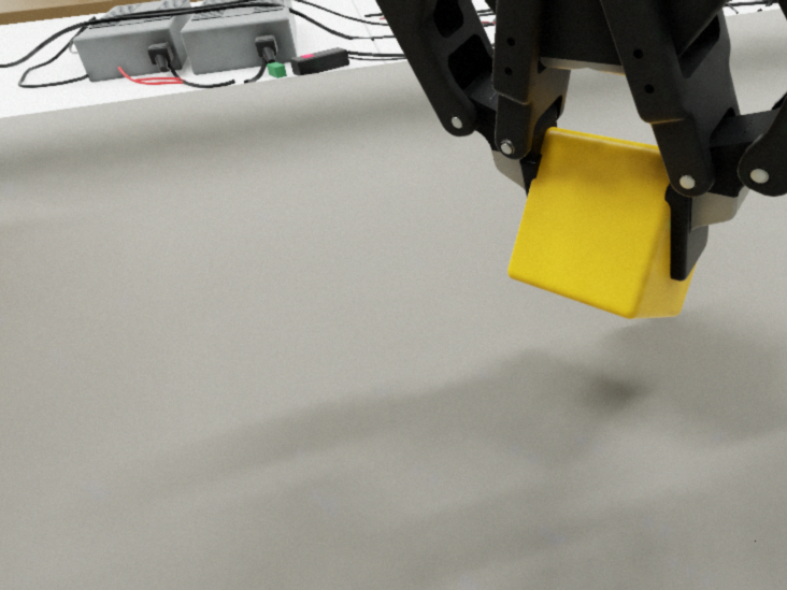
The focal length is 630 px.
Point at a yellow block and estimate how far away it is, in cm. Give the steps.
Pixel: (581, 253)
Edges: (591, 306), (636, 141)
Apparent size = sqrt((636 - 591)^2 + (306 - 141)^2) = 171 px
Real size ≈ 5.1 cm
Distance from the camera = focal length * real size / apparent size = 630 * 5.1 / 171 = 18.8 cm
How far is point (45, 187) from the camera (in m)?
0.450
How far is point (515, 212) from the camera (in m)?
0.361
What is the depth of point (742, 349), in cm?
24.8
